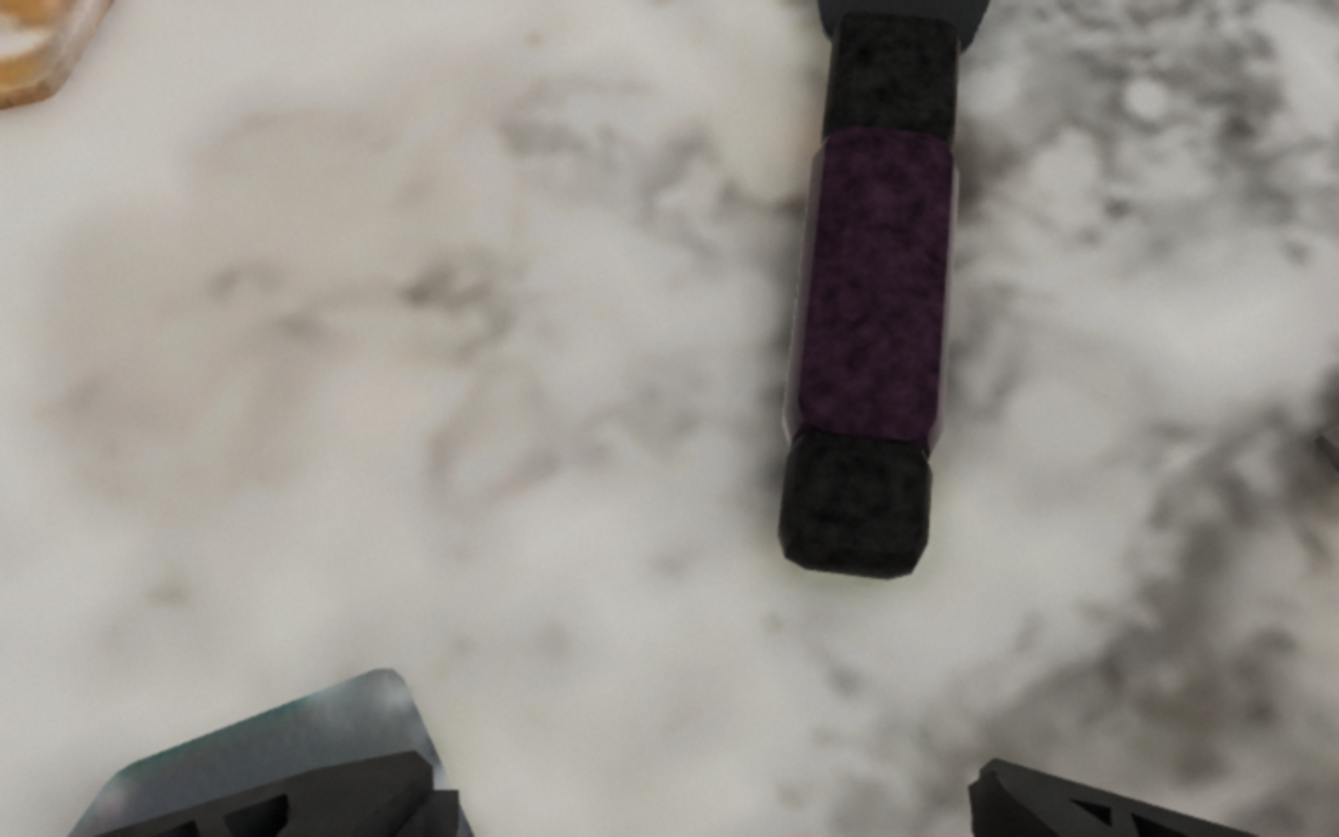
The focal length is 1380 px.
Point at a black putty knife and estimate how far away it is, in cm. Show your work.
Location: (842, 405)
Edge pixels: (798, 275), (951, 291)
Span in the image = √((951 − 798)² + (291 − 275)²) = 154 px
Real span ≈ 2.0 cm
Distance from the camera = focal length × real span ÷ span in the image = 1380 × 2.0 ÷ 154 = 17.9 cm
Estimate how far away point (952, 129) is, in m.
0.189
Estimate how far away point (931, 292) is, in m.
0.175
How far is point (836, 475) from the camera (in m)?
0.166
